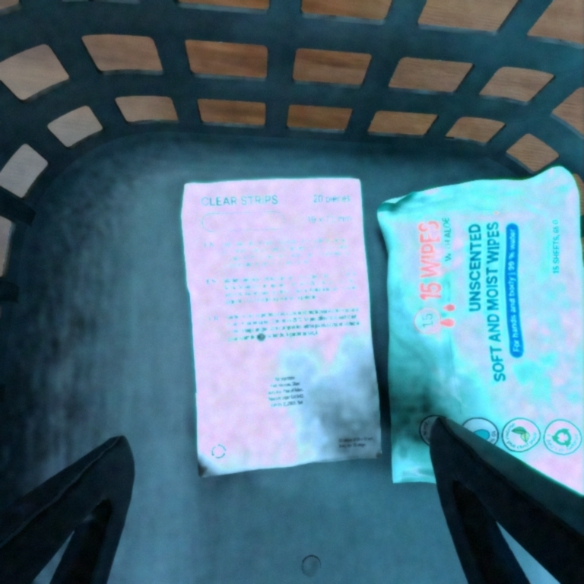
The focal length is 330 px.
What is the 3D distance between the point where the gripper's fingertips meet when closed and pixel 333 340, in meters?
0.043

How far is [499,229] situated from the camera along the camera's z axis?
4.91 inches

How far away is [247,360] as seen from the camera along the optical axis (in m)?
0.117

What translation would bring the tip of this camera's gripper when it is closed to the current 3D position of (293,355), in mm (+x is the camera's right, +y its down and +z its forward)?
(4, -20, 26)

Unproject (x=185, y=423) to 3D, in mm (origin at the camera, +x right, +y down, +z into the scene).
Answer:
(-44, 55, 138)

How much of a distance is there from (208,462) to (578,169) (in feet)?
0.592

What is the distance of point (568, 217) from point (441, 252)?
0.049 meters

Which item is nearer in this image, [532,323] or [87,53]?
[87,53]

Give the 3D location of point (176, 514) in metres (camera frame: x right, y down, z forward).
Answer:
(-0.046, 0.089, 0.132)

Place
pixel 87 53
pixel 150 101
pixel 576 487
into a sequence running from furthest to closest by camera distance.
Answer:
pixel 150 101 → pixel 576 487 → pixel 87 53

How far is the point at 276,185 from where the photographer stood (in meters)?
0.120

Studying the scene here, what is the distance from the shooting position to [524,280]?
126mm

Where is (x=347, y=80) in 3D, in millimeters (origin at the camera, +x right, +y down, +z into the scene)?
(33, -128, 200)

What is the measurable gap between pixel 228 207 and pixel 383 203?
0.065m

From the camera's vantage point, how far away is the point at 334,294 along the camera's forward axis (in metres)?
0.123

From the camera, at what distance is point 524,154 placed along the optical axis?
20.5 centimetres

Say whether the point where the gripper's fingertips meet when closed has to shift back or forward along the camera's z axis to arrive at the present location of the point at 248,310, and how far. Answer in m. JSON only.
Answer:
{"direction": "forward", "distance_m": 0.026}

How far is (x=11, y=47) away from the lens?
9.3 cm

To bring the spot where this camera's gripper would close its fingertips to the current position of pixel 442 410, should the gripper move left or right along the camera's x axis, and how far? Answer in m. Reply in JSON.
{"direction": "right", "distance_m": 0.062}

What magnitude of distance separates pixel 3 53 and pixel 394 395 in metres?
0.170

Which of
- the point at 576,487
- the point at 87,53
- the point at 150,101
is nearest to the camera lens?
the point at 87,53

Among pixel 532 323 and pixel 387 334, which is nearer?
pixel 532 323

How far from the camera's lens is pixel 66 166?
5.19 inches

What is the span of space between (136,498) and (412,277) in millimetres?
141

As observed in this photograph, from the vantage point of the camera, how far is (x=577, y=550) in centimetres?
4.5

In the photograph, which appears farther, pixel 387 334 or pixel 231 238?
pixel 387 334

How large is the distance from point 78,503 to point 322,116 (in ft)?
0.667
